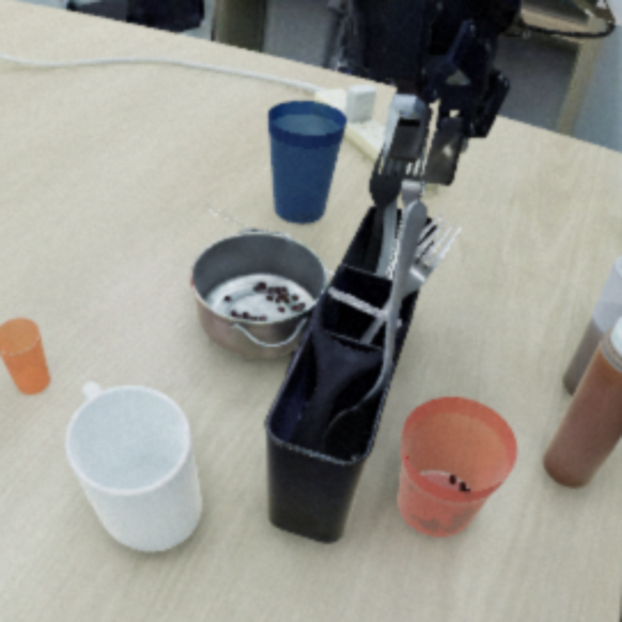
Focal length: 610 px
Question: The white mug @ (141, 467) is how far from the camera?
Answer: 427mm

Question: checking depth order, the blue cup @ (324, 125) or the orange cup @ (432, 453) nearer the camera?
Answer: The orange cup

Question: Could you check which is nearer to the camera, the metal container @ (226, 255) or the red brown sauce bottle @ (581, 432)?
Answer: The red brown sauce bottle

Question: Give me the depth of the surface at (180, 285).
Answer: 584mm

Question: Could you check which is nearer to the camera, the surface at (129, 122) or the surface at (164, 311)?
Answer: The surface at (164, 311)

